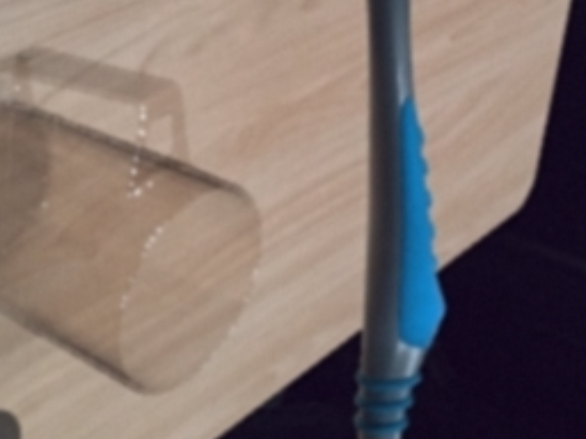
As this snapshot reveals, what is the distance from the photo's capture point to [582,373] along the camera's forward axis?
2074 millimetres

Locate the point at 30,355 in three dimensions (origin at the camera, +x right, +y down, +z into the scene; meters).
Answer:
(-0.108, 0.056, 0.579)

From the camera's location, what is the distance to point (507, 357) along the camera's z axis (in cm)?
211.2

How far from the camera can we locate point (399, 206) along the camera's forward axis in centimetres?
19.4

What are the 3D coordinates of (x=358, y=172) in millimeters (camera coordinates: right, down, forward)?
(36, -26, 767)

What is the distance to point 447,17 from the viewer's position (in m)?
0.790

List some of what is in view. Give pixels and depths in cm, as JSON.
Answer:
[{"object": "clear cup", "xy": [124, 220], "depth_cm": 44.3}]

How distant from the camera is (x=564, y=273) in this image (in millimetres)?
2054

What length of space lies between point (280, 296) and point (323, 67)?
0.130 m

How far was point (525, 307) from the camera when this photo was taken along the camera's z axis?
6.810 feet

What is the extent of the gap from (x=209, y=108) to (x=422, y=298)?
1.414ft

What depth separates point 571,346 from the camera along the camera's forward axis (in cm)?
208.3

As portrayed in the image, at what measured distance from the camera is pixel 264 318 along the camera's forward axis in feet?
2.420
